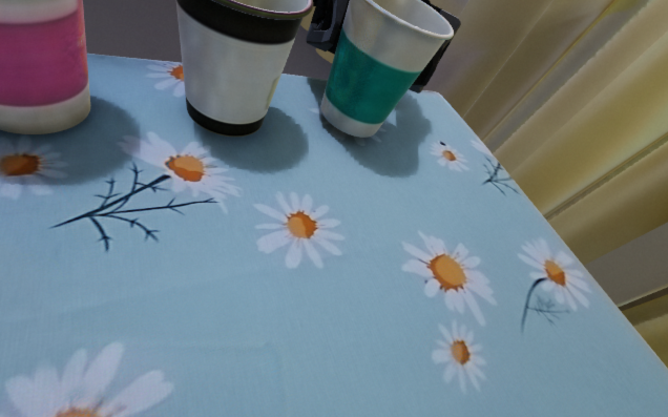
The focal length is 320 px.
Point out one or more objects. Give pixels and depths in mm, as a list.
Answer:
- white paper cup [371, 92]: 233 mm

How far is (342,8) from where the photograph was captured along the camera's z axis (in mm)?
227

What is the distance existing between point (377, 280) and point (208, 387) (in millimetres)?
106

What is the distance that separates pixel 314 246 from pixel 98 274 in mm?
108

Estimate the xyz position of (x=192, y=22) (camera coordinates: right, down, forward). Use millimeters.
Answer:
(-73, -97, 169)

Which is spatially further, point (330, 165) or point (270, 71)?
point (330, 165)

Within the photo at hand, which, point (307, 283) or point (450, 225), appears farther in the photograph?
point (450, 225)

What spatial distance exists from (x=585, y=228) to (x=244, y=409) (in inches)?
28.63

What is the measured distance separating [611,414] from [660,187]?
0.520m

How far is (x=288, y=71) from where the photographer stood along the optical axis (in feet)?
4.171

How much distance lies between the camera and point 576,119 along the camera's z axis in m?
0.656

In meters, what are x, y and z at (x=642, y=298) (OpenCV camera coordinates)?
(0.551, 0.161, 0.580)

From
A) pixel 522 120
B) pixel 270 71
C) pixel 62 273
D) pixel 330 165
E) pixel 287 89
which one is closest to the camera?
pixel 62 273

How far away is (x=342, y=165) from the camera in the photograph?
254 millimetres

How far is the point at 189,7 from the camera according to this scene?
16.4cm

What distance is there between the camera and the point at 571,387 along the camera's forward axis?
0.203m

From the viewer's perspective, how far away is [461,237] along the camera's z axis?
0.252m

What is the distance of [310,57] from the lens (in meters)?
1.408
